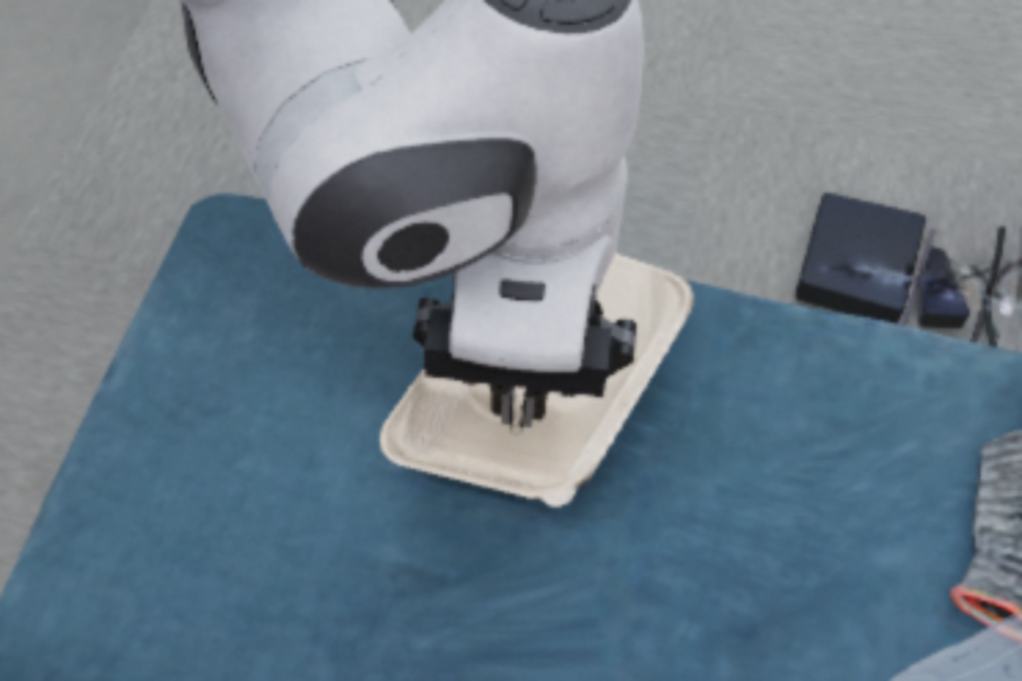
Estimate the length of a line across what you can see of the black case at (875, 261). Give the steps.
Real size ≈ 13.7 cm
Edges: (807, 245), (914, 270)
Apparent size = √((914 - 807)² + (270 - 245)²) = 110 px
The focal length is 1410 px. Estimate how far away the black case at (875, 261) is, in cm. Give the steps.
Depth = focal length × real size / apparent size = 1410 × 13.7 / 110 = 175.6 cm
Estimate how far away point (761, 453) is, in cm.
87.3
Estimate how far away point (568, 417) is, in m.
0.891
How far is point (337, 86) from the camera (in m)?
0.596
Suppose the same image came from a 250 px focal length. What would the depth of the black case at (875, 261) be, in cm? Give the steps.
Depth = focal length × real size / apparent size = 250 × 13.7 / 110 = 31.1 cm
